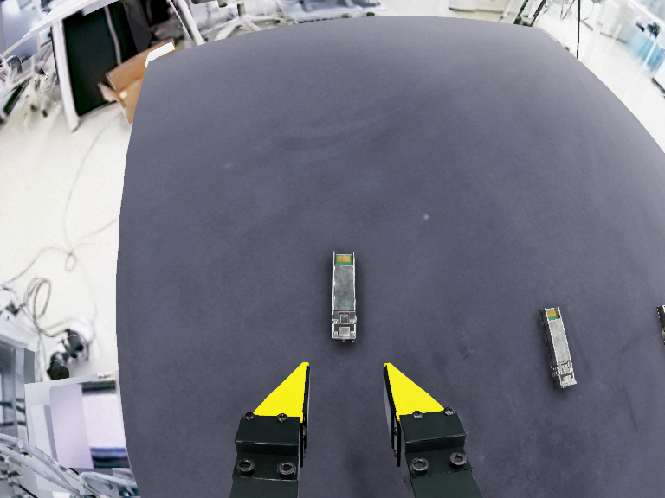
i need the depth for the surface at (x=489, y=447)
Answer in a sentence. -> The z-distance from the camera to the surface at (x=489, y=447) is 15.3 centimeters.
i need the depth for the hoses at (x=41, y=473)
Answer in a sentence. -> The z-distance from the camera to the hoses at (x=41, y=473) is 27.3 centimeters.
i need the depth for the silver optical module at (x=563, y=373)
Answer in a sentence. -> The z-distance from the camera to the silver optical module at (x=563, y=373) is 16.3 centimeters.
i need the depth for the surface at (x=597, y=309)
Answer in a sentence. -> The z-distance from the camera to the surface at (x=597, y=309) is 19.0 centimeters.
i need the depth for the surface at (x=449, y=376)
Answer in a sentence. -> The z-distance from the camera to the surface at (x=449, y=376) is 17.5 centimeters.
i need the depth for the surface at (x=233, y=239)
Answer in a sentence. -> The z-distance from the camera to the surface at (x=233, y=239) is 21.8 centimeters.
